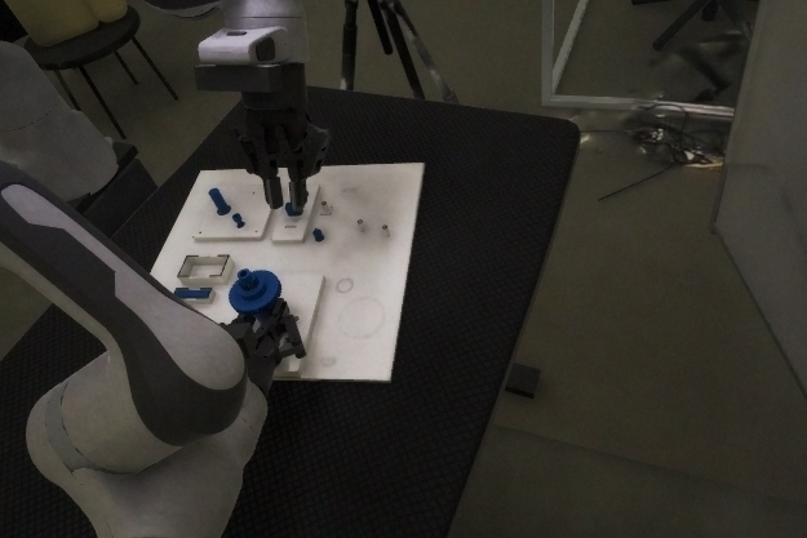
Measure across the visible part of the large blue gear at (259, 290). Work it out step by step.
Actual size ≈ 6.0 cm
Endpoints: (232, 306), (278, 281)
Apparent size = √((278 − 232)² + (306 − 281)²) = 52 px
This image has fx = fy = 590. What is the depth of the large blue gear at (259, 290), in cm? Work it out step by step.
Depth = focal length × actual size ÷ apparent size = 590 × 6.0 ÷ 52 = 68.1 cm
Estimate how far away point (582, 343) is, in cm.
155.2
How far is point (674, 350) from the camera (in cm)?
150.7
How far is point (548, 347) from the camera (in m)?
1.56
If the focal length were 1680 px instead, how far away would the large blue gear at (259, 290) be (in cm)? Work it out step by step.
Depth = focal length × actual size ÷ apparent size = 1680 × 6.0 ÷ 52 = 193.8 cm
